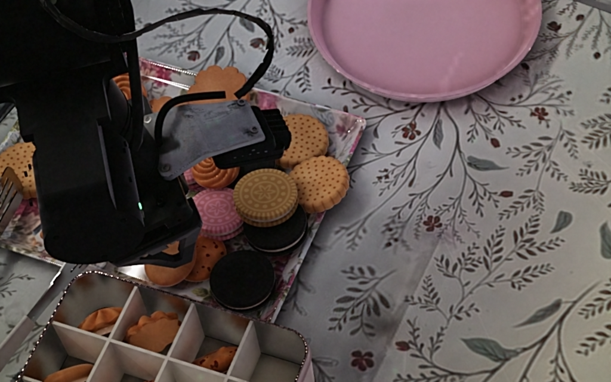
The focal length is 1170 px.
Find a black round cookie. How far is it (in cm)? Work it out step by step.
Position in the image: (237, 290)
Edge pixels: (211, 289), (275, 273)
Size in pixels = √((275 - 211)² + (289 - 273)²) = 66 px
Real size ≈ 4.9 cm
Depth = focal length × real size / size in pixels = 1170 × 4.9 / 66 = 86.9 cm
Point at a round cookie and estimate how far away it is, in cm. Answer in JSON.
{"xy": [323, 194], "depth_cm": 90.4}
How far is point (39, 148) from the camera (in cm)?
64.7
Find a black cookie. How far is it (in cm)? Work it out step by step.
Position in the image: (287, 240)
Edge pixels: (247, 243), (307, 223)
Size in pixels = √((307 - 247)² + (243 - 223)²) = 63 px
Real size ≈ 4.8 cm
Depth = focal length × real size / size in pixels = 1170 × 4.8 / 63 = 89.1 cm
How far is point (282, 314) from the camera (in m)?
0.87
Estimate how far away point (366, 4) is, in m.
1.04
